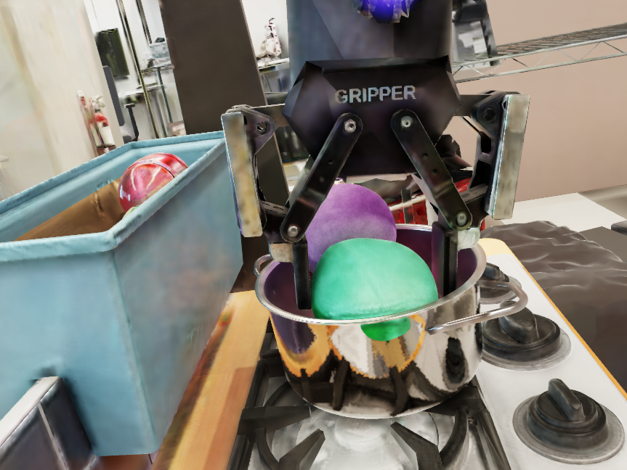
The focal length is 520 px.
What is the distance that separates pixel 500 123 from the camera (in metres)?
0.244

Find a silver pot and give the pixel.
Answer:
(317, 357)

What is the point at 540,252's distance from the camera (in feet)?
3.617

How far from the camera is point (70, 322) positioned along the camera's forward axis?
22.3 centimetres

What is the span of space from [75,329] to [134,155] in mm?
253

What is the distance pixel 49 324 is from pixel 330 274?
12.8 cm

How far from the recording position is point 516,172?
0.815 feet

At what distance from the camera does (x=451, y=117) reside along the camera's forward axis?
245mm

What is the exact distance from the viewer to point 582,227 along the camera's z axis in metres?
1.987

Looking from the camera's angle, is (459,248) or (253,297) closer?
(459,248)

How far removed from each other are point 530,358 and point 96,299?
252 mm

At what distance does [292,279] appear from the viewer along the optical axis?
0.342 metres

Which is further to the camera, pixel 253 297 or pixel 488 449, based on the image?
pixel 253 297

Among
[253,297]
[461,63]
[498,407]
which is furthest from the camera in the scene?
[461,63]

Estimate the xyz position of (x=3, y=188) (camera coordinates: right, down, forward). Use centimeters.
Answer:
(-111.2, -16.8, 184.5)

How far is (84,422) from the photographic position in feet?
0.808

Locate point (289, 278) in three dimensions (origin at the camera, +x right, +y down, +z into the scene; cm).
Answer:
(-1.6, 2.8, 34.0)

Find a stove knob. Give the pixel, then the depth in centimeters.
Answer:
(553, 407), 26.7 centimeters

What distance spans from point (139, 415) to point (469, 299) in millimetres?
169
